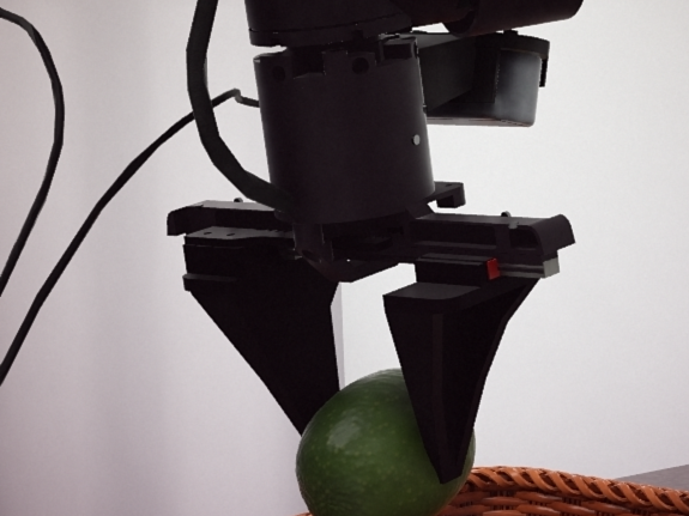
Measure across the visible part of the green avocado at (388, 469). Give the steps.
Real size: about 5.6 cm
Endpoints: (317, 411), (440, 512)
Size in pixels = sqrt((440 - 317)^2 + (512 - 411)^2) = 159 px
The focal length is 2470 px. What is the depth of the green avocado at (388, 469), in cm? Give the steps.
Depth = focal length * real size / size in pixels = 2470 * 5.6 / 159 = 87.0 cm
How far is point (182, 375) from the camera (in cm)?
213.3
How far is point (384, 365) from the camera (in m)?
2.163
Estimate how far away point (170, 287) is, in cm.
211.8
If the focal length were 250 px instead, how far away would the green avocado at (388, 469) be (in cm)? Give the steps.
Depth = focal length * real size / size in pixels = 250 * 5.6 / 159 = 8.8 cm
